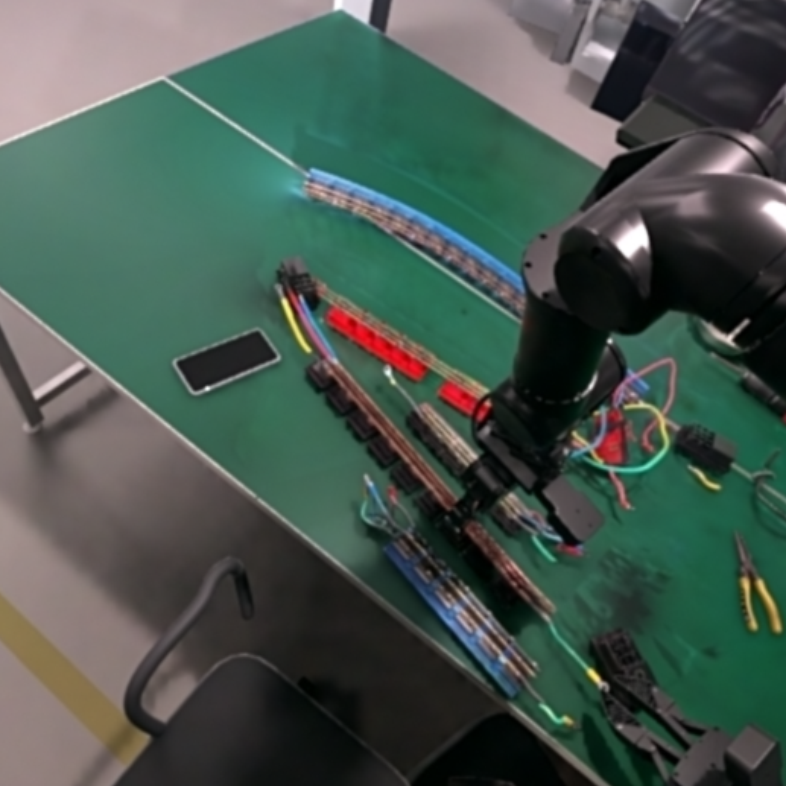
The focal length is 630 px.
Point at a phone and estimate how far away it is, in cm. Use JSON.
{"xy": [244, 359], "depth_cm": 100.9}
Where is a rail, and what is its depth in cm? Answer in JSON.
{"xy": [415, 472], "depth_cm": 93.7}
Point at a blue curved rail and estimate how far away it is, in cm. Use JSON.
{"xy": [444, 239], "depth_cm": 123.0}
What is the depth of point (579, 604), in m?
0.914
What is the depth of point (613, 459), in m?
0.996
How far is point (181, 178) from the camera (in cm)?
121.8
